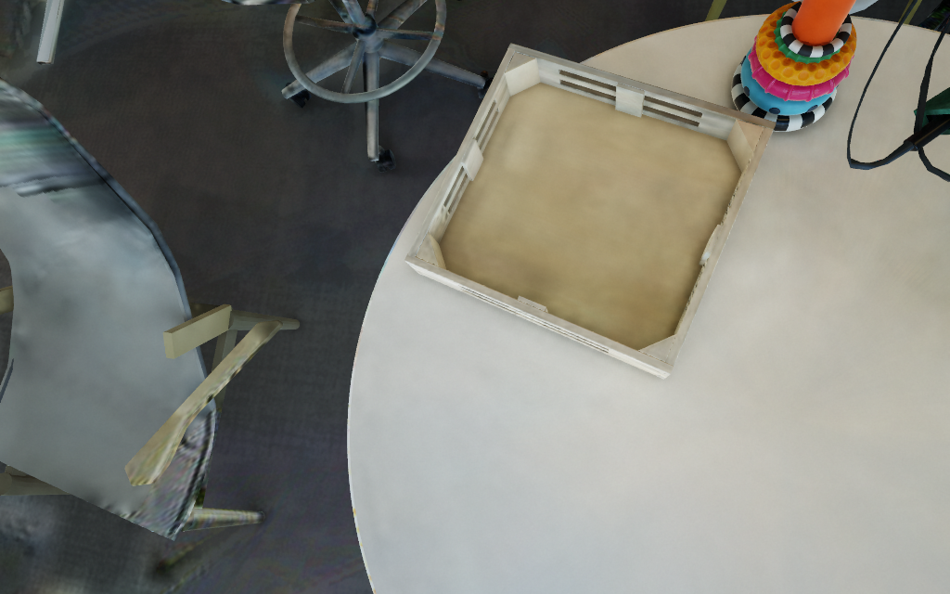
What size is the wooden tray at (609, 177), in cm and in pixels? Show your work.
Real span ≈ 29.9 cm
Edge pixels: (462, 142), (721, 251)
Apparent span = √((721 - 462)² + (251 - 142)²) = 281 px
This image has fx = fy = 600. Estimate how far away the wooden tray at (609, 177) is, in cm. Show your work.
Distance from the camera = focal length × real span / apparent span = 600 × 29.9 / 281 = 63.8 cm
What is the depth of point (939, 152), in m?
0.627
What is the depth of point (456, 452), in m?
0.656
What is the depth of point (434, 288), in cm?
70.2
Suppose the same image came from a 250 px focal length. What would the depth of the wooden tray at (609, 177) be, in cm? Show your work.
Distance from the camera = focal length × real span / apparent span = 250 × 29.9 / 281 = 26.6 cm
